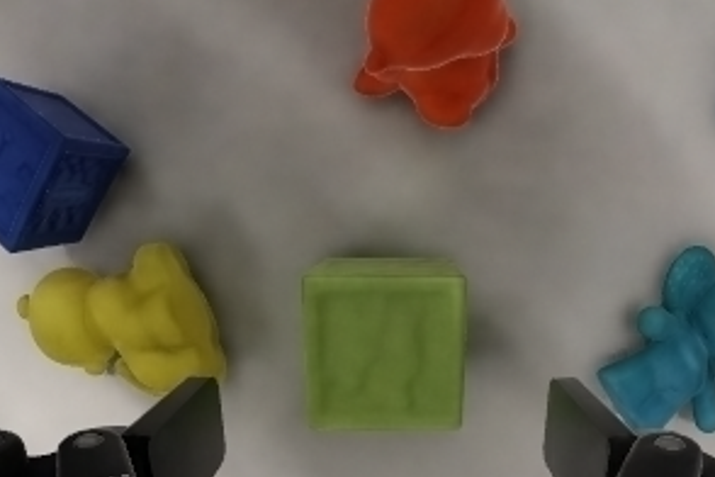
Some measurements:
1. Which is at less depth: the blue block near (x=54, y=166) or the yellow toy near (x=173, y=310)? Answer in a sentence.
In the depth comparison of the blue block near (x=54, y=166) and the yellow toy near (x=173, y=310), the closer one is the blue block.
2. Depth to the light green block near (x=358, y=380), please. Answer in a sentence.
The estimated depth of the light green block near (x=358, y=380) from the camera is 17.0cm.
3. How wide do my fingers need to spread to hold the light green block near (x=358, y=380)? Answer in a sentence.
The estimated width of the light green block near (x=358, y=380) is 5.3cm.
